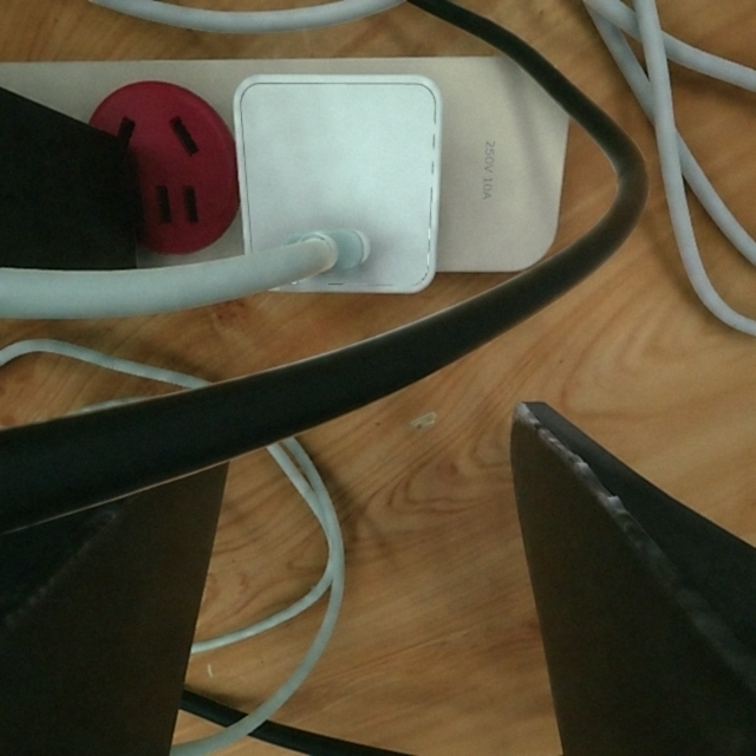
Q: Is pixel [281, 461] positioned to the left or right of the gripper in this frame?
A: left
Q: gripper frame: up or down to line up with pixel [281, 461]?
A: down
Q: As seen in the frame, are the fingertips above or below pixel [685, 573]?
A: above
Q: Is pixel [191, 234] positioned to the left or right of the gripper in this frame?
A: left
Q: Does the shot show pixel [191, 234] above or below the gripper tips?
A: above
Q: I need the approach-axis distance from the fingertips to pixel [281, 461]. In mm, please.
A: 49
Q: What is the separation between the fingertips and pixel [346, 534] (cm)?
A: 8.8
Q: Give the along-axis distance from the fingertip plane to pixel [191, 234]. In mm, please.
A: 33
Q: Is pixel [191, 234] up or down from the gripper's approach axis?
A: up
